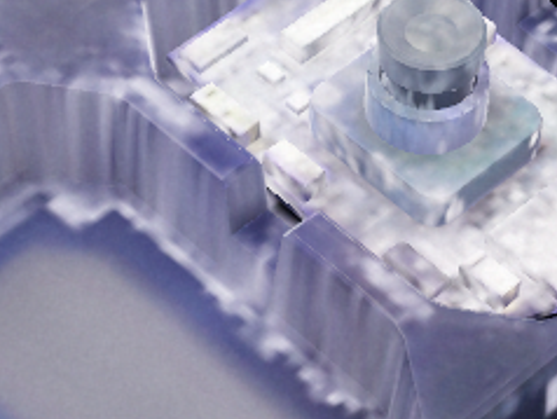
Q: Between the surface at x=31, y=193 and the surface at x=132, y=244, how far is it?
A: 1.6 cm
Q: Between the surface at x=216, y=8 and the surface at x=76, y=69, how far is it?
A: 3.0 cm
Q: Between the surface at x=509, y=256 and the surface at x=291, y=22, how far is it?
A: 4.9 cm
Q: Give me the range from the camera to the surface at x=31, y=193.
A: 34.6 cm
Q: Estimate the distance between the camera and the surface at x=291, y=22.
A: 35.5 cm
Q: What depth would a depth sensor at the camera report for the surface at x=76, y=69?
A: 33.9 cm
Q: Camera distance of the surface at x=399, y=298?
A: 31.4 cm
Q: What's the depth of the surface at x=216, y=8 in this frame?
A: 36.0 cm
